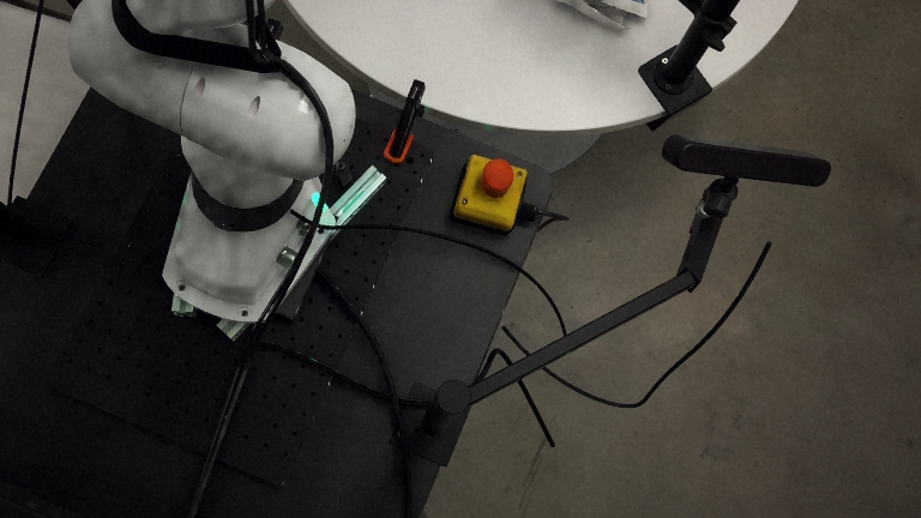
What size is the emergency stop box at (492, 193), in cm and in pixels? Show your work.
Real span ≈ 10.3 cm
Edge pixels: (457, 184), (535, 206)
Apparent span = √((535 - 457)² + (206 - 184)²) = 81 px
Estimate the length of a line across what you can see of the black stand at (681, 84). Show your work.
Real span ≈ 9.1 cm
Edge pixels: (656, 56), (697, 103)
Apparent span = √((697 - 656)² + (103 - 56)²) = 62 px
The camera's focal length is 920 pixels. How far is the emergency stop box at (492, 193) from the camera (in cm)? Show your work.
Depth = focal length × real span / apparent span = 920 × 10.3 / 81 = 117.0 cm
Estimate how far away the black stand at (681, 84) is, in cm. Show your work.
Depth = focal length × real span / apparent span = 920 × 9.1 / 62 = 135.0 cm
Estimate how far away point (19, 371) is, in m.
1.095
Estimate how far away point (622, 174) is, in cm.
204.9
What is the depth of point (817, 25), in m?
2.172
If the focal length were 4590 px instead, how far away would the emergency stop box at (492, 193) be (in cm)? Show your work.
Depth = focal length × real span / apparent span = 4590 × 10.3 / 81 = 583.7 cm
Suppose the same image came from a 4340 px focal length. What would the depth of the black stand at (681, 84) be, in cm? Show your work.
Depth = focal length × real span / apparent span = 4340 × 9.1 / 62 = 637.0 cm
